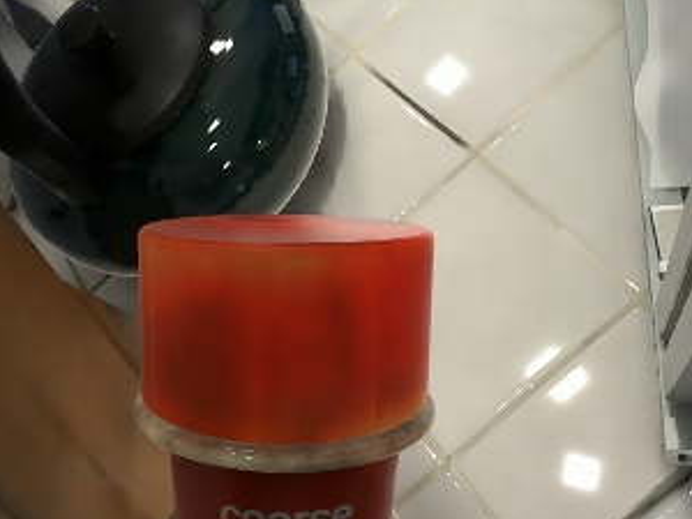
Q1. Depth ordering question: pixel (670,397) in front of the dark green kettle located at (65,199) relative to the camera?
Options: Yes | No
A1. Yes

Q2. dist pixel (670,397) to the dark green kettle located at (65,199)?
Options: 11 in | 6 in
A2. 11 in

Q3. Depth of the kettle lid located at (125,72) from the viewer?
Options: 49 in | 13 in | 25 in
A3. 13 in

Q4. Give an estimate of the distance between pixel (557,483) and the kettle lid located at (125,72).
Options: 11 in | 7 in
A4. 11 in

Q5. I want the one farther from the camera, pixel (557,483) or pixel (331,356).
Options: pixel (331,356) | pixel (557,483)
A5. pixel (557,483)

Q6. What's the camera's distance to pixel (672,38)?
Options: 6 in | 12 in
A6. 12 in

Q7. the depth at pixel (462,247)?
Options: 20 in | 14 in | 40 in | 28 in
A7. 14 in

